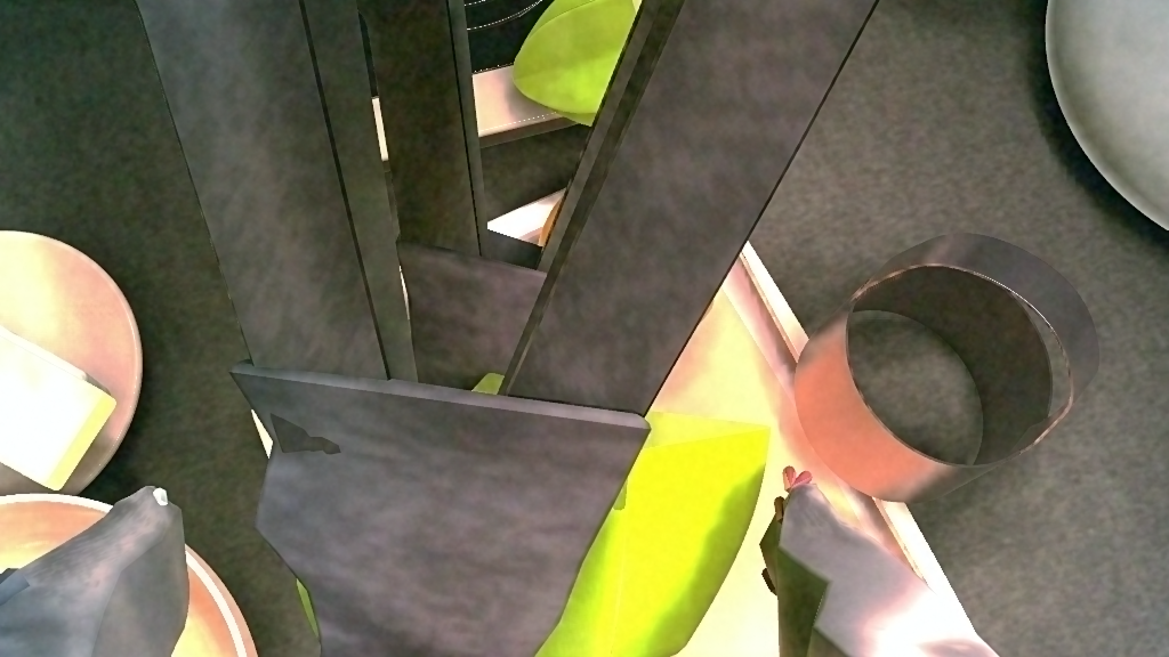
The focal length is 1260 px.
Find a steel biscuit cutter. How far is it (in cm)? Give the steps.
Pixel: (990, 337)
Edges: (861, 285), (1023, 452)
Span in the image = sqrt((1023 - 861)^2 + (452 - 285)^2) = 233 px
True span ≈ 6.0 cm
Distance from the camera = focal length * true span / span in the image = 1260 * 6.0 / 233 = 32.4 cm
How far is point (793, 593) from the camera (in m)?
0.109
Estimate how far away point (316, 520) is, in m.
0.087
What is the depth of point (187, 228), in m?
0.372
